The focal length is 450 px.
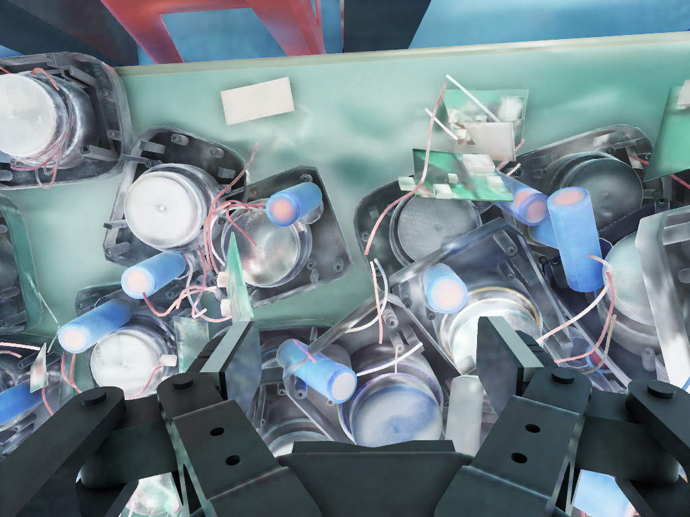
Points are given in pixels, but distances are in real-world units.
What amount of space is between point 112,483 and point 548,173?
1.083 ft

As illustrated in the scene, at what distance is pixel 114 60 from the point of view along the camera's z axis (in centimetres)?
92.6

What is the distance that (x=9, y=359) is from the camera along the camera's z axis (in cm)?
35.0

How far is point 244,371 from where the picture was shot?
13.3 centimetres

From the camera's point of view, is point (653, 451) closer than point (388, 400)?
Yes

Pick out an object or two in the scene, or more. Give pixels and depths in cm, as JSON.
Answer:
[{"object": "rectangular strip", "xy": [279, 100], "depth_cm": 33.1}]

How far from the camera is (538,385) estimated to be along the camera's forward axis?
102 mm

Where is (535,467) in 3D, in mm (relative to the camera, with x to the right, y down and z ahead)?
(30, 33, 70)

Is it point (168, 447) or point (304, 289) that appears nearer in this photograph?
point (168, 447)

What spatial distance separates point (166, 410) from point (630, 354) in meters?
0.26

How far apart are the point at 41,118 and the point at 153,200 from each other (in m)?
0.09

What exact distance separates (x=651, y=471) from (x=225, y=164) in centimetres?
31.6

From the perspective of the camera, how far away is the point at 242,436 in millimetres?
79

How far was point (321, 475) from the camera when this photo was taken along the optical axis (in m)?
0.08

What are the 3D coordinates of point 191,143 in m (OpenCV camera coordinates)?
(-0.117, -0.088, 0.341)

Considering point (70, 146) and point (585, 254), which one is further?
point (70, 146)

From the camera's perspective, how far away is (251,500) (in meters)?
0.06

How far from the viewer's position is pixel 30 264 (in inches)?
13.85
